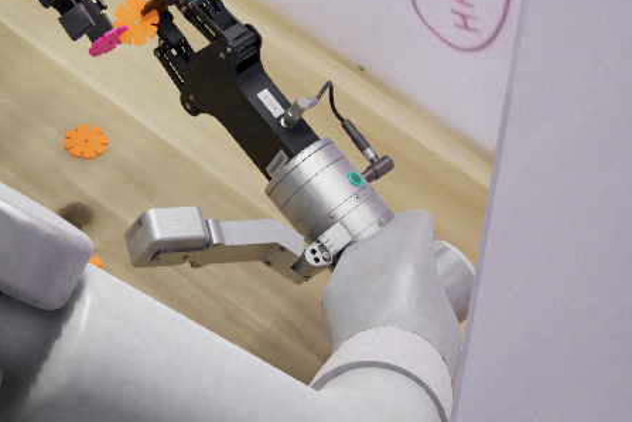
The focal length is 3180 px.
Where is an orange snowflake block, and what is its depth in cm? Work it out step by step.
Location: (77, 146)
Endpoints: (63, 141), (107, 141)
Apparent size = 107 − 63 = 44 px
True size ≈ 3.2 cm
Distance = focal length × true size / apparent size = 3180 × 3.2 / 44 = 231.3 cm
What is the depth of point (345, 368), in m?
1.843
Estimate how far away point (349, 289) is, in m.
1.973
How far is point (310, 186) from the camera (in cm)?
207.7
